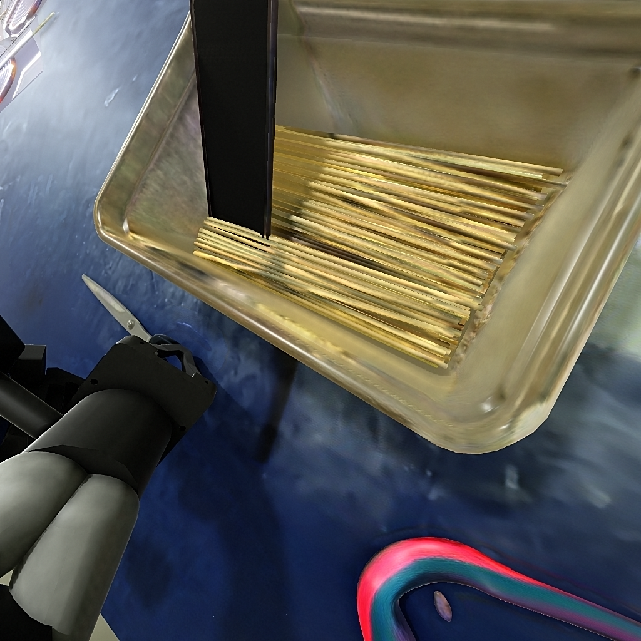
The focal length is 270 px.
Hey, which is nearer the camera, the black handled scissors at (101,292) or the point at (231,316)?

point at (231,316)

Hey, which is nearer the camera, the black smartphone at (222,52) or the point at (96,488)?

point at (96,488)

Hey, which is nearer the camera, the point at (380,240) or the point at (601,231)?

point at (601,231)

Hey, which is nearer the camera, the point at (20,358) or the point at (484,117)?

point at (484,117)

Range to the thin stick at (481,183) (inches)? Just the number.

6.7

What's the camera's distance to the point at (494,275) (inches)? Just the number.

7.7

